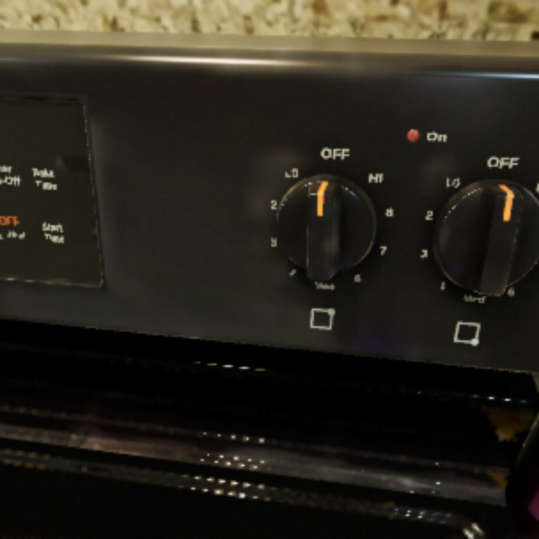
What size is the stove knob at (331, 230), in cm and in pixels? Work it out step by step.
Physical size ≈ 4.6 cm
Edges: (292, 188), (359, 260)
Size in the image = √((359 − 292)² + (260 − 188)²) = 98 px
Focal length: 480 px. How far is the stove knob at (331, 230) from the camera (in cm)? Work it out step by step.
Depth = focal length × physical size ÷ size in the image = 480 × 4.6 ÷ 98 = 22.5 cm
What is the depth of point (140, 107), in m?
0.224
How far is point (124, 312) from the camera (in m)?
0.267
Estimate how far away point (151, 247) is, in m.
0.250
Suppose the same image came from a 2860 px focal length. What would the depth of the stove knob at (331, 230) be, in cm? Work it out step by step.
Depth = focal length × physical size ÷ size in the image = 2860 × 4.6 ÷ 98 = 134.2 cm
